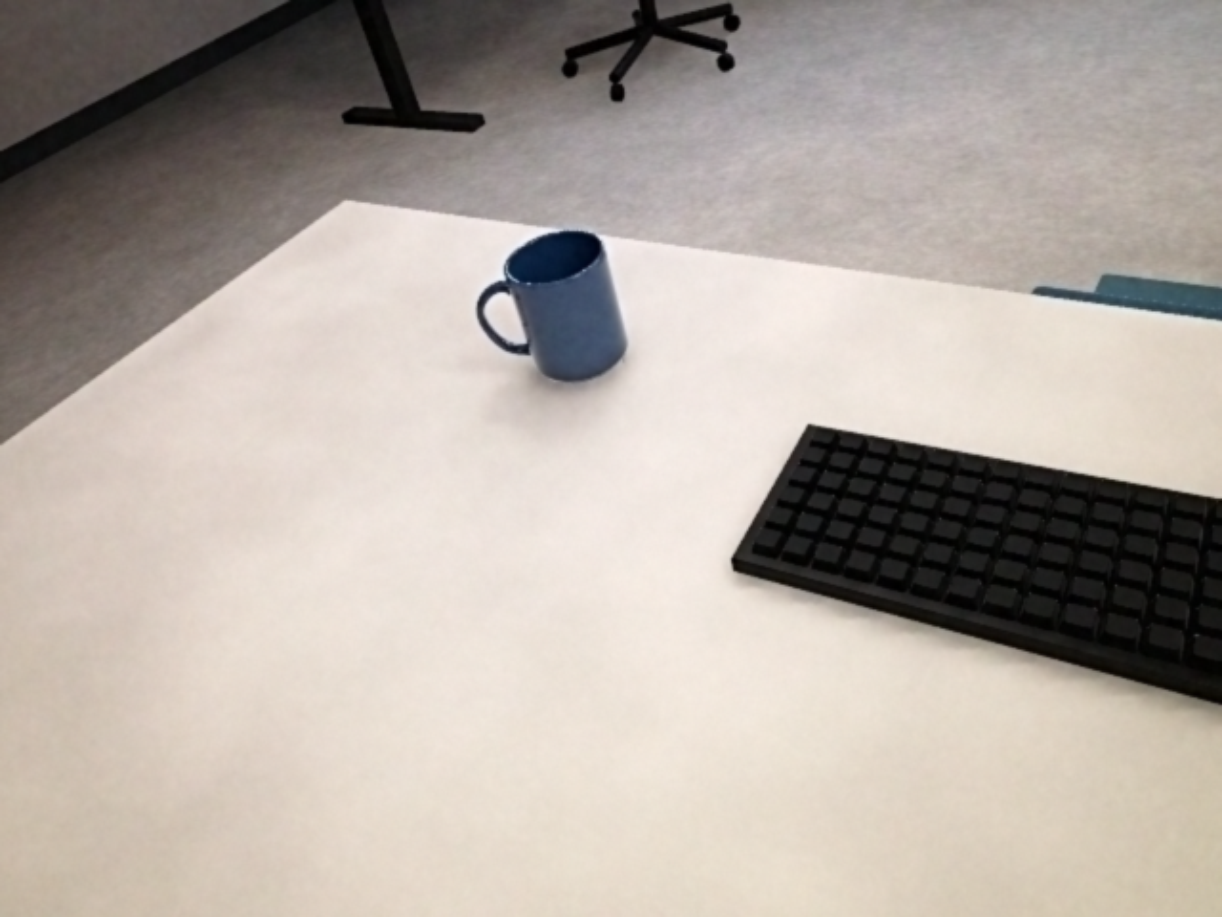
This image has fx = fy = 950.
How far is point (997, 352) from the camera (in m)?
0.675
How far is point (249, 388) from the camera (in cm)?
85.9
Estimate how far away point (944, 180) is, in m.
2.276
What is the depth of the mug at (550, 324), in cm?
75.1
